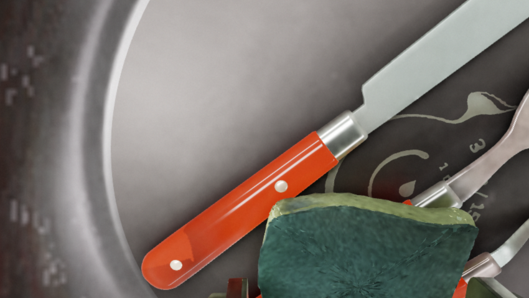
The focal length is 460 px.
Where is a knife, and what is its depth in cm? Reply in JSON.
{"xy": [507, 9], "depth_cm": 13.6}
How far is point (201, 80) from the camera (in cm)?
15.2
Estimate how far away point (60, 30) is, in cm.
13.6
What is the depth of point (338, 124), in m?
0.151
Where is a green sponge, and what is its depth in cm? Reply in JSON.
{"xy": [334, 238], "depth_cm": 14.7}
